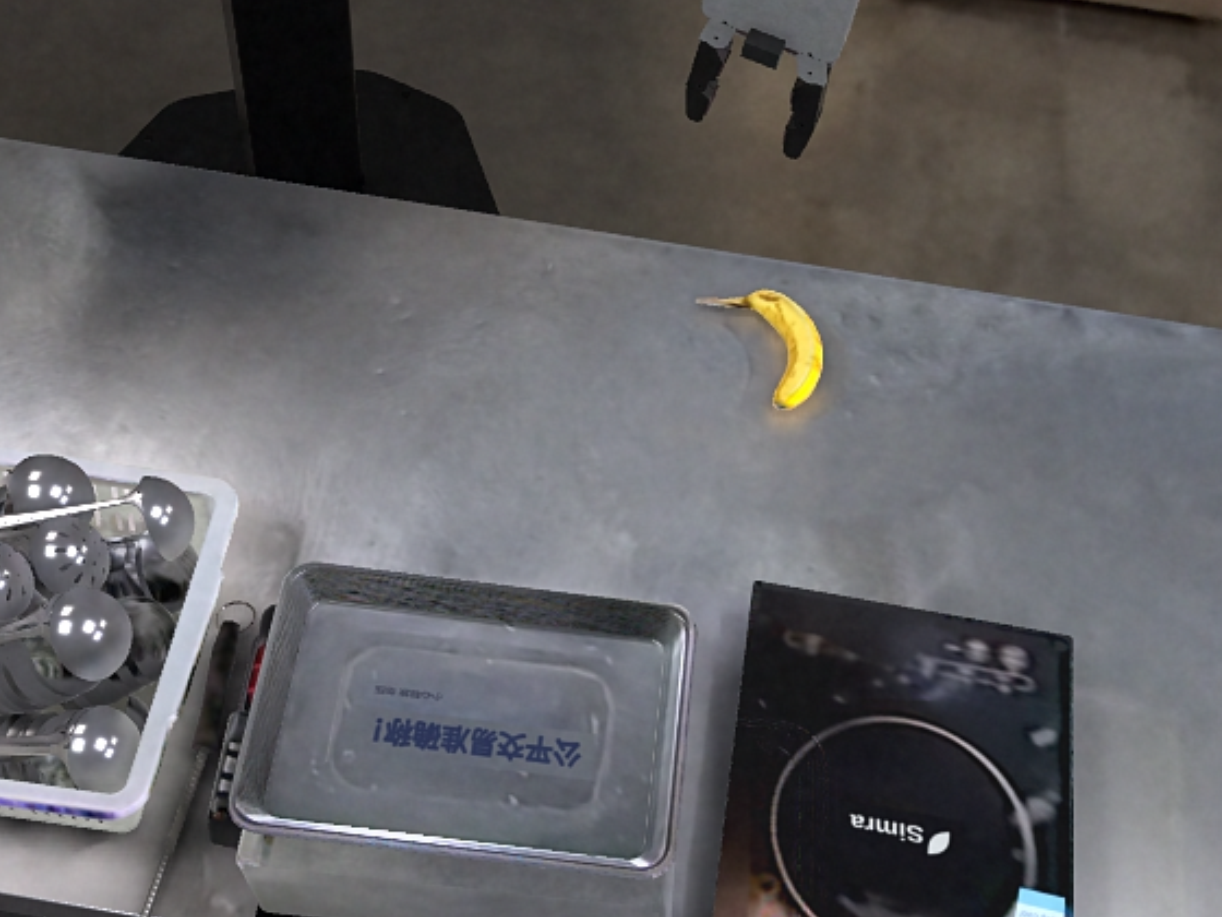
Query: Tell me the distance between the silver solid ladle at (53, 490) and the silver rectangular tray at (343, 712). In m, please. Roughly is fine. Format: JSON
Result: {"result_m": 0.3}
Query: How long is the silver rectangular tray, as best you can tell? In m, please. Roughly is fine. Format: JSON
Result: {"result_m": 0.3}
